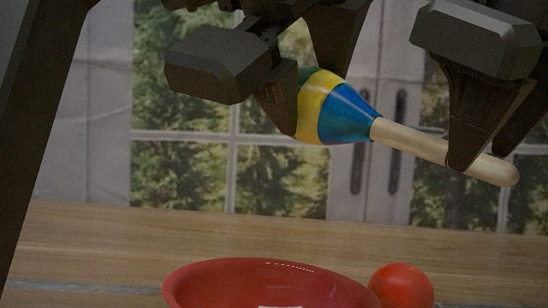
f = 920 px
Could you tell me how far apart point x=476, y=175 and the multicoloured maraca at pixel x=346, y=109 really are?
10.0 cm
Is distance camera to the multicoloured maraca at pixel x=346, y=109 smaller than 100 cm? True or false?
True
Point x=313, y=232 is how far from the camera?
104.2 cm
